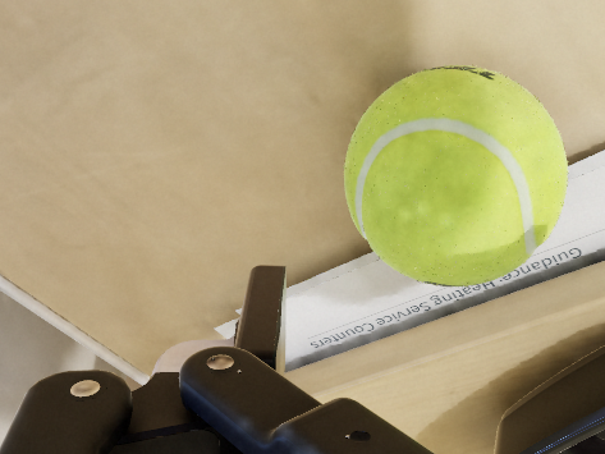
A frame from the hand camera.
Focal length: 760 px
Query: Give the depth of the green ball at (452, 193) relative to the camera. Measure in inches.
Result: 7.9 inches
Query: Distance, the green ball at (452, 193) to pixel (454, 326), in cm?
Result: 11.5 centimetres
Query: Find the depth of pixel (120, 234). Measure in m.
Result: 0.307 metres
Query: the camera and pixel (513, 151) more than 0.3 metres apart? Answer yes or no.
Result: No
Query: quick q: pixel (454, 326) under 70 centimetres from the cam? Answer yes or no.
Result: Yes
